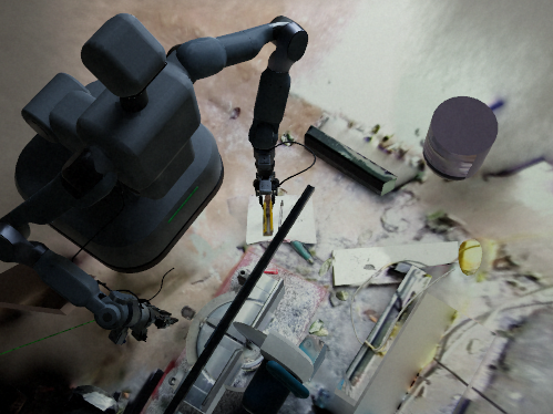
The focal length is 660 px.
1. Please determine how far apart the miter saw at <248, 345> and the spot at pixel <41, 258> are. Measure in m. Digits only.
0.70
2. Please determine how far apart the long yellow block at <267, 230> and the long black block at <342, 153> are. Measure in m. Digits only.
0.39
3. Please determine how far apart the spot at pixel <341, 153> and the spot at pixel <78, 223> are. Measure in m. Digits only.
0.95
